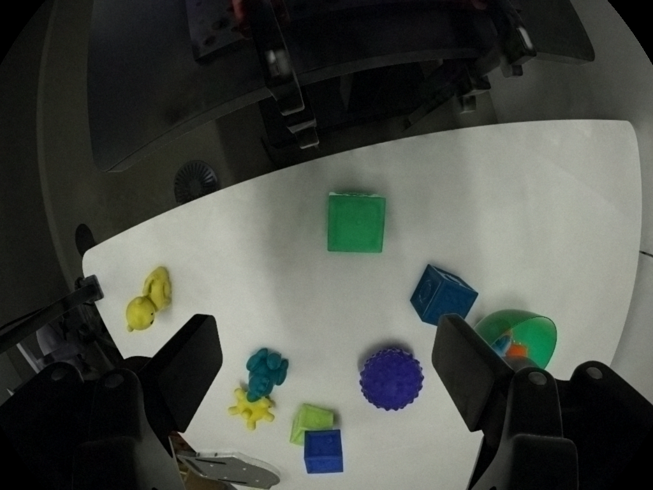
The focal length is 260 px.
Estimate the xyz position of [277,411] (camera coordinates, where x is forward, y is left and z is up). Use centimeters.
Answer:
(37.7, 8.6, -29.0)

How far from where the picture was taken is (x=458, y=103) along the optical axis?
0.229 metres

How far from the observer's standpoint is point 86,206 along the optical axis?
0.921 metres

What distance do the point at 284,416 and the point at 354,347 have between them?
0.199m

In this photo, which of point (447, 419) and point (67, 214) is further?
point (67, 214)

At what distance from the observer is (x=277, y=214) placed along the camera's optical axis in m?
0.296

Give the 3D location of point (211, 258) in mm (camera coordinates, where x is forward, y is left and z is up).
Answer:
(312, 150, -17)

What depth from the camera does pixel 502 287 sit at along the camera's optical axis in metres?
0.311

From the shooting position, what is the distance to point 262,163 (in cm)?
86.9

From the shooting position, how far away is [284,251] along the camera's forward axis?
30.7 cm

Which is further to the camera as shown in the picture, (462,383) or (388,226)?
(388,226)

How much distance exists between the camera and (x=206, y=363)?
7.2 cm

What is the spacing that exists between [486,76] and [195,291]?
43.8 cm

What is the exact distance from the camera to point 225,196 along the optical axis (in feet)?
0.960

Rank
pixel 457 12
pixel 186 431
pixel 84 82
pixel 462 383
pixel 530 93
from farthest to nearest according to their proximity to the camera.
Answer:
1. pixel 84 82
2. pixel 530 93
3. pixel 186 431
4. pixel 457 12
5. pixel 462 383

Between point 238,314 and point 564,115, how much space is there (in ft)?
3.107

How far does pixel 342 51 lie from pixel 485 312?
0.371m
